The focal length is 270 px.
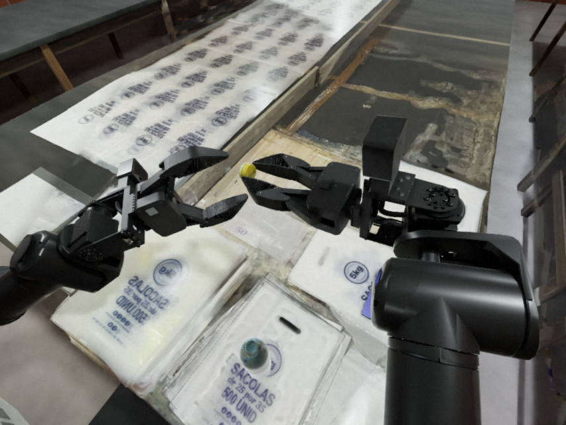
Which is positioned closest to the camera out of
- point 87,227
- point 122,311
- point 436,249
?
point 436,249

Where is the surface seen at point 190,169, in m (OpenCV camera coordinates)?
(-0.133, -0.063, 0.389)

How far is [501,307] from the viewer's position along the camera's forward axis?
234 mm

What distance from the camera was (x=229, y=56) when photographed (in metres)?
1.769

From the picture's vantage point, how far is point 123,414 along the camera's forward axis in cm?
97.0

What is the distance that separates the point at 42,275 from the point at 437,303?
526 mm

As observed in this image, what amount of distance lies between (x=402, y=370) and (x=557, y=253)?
1.642m

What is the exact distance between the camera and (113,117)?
131.6 cm

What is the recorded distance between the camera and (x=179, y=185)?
1.040m

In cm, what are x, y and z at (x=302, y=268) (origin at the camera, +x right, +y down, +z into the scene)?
(5.5, 16.3, 80.2)

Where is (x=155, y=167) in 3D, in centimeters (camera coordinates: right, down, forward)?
(-52.2, -18.6, 110.0)

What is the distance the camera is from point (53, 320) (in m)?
0.601

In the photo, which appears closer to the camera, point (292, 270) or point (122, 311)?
point (122, 311)

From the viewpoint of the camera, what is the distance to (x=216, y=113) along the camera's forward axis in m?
1.325

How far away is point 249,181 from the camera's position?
0.408m

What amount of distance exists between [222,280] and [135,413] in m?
0.728

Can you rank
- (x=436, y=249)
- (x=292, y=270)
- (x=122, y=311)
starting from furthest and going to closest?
1. (x=292, y=270)
2. (x=122, y=311)
3. (x=436, y=249)

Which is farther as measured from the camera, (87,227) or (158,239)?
(158,239)

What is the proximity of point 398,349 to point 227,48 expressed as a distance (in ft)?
6.826

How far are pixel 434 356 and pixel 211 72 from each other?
177.1 cm

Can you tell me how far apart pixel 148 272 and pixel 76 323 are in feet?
0.575

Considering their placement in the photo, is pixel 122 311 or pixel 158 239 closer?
pixel 122 311

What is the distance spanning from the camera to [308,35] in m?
1.982
